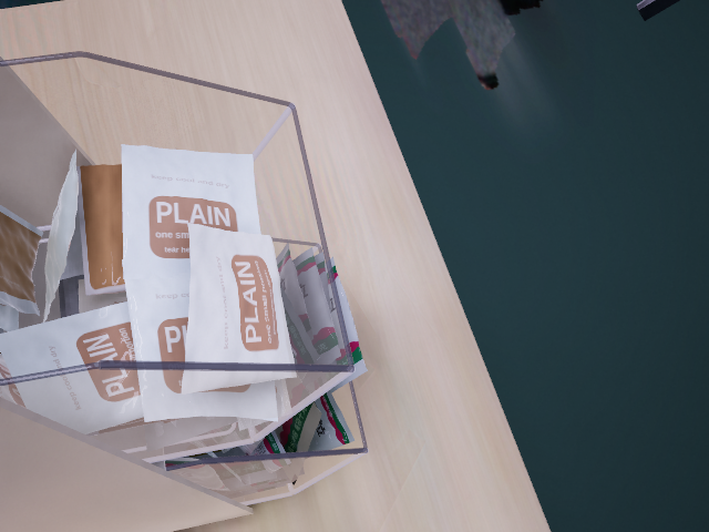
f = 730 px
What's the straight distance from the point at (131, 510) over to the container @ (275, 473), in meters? about 0.070 metres
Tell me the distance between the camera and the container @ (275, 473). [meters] about 0.369 metres
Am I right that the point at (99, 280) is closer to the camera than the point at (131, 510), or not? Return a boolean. true
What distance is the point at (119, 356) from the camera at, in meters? about 0.284 metres
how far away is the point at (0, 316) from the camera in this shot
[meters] about 0.317 metres
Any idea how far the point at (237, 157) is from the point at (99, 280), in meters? about 0.084 metres
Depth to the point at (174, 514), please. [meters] about 0.381 metres
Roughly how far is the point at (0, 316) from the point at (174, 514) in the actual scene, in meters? about 0.138 metres
